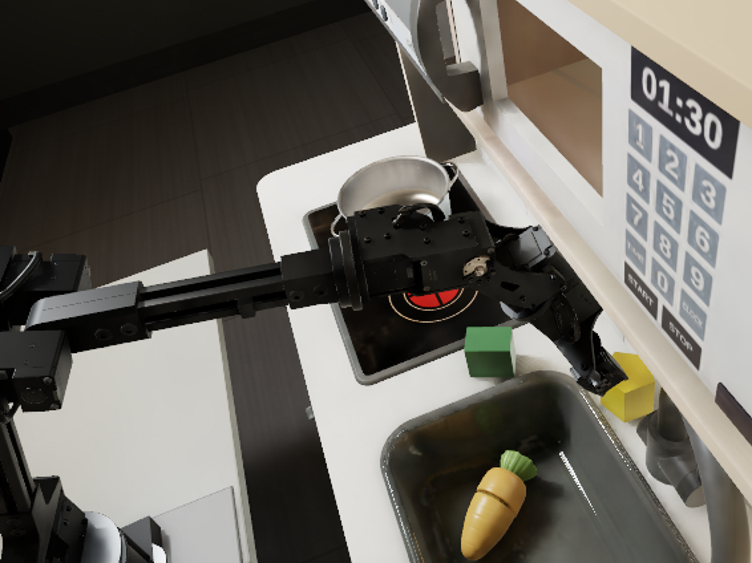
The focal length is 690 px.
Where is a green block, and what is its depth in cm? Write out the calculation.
Location: (481, 341)
Edge pixels: (464, 351), (515, 351)
Span in the image = 515 - 464 = 51 px
Actual span ≈ 4.4 cm
Depth = focal length * actual span / span in the image = 690 * 4.4 / 51 = 59.5 cm
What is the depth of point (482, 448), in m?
0.60
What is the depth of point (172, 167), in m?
2.05
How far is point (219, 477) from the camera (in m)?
0.72
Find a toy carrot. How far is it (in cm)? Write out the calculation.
Location: (486, 507)
Edge pixels: (474, 496), (515, 517)
Span in the image = sqrt((515 - 474)^2 + (517 - 496)^2) = 46 px
Actual span ≈ 3.6 cm
Depth = focal length * actual span / span in the image = 690 * 3.6 / 46 = 54.0 cm
